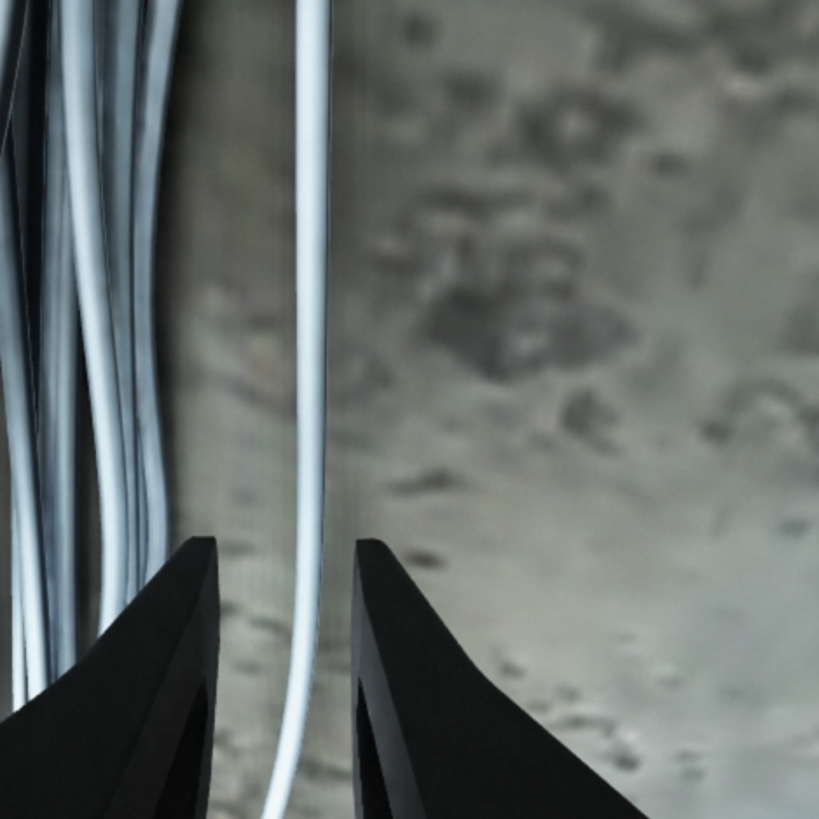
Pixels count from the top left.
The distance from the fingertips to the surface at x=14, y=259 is 46 millimeters.
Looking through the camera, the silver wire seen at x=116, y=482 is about 126 millimeters away.
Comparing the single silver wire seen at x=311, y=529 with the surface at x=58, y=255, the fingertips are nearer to the single silver wire seen at x=311, y=529.
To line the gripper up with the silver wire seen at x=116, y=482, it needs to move 21 millimeters left.
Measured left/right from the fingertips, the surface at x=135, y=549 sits 21 millimeters left.
